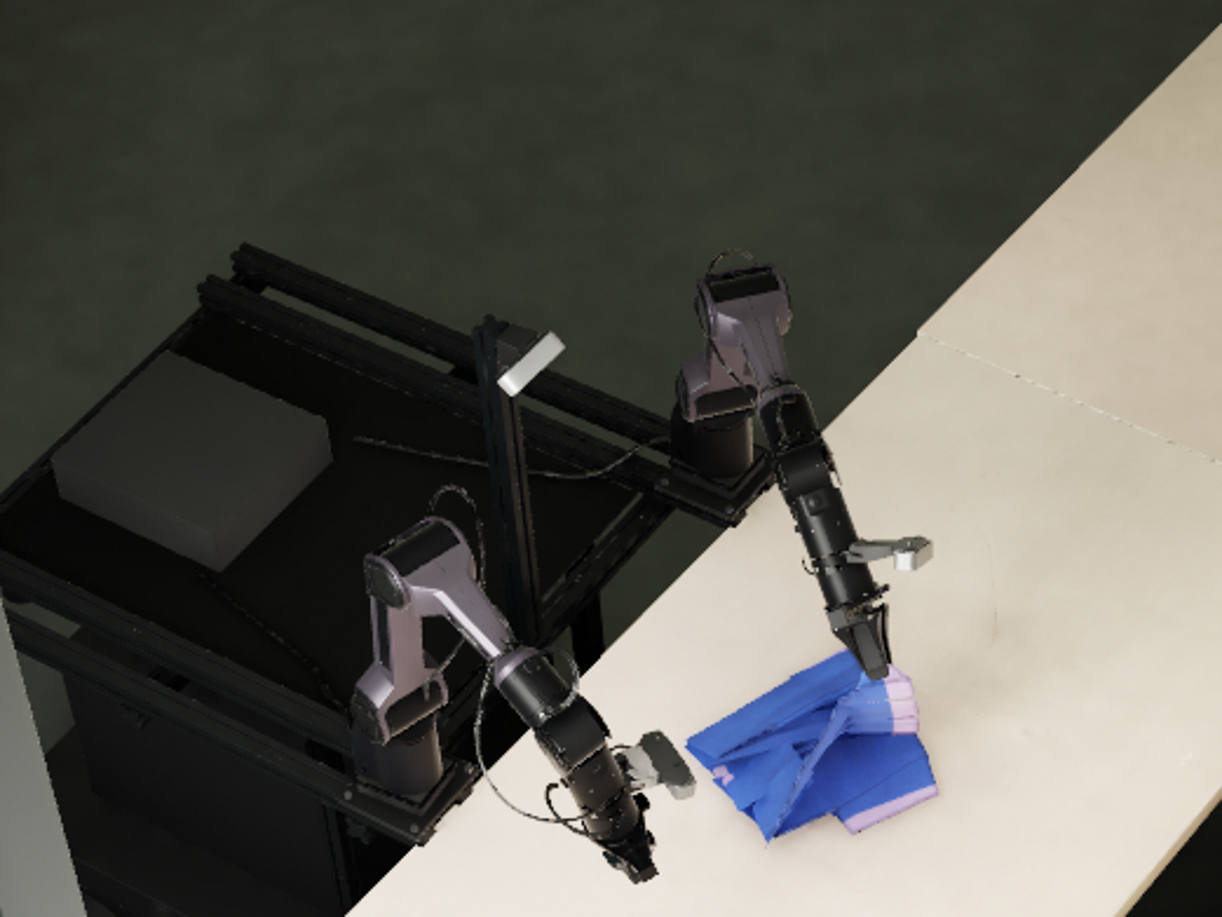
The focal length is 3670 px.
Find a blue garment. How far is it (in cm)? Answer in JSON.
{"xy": [782, 761], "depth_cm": 412.5}
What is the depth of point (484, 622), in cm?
375.4
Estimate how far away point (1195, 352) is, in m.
4.562
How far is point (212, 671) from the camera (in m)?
4.329
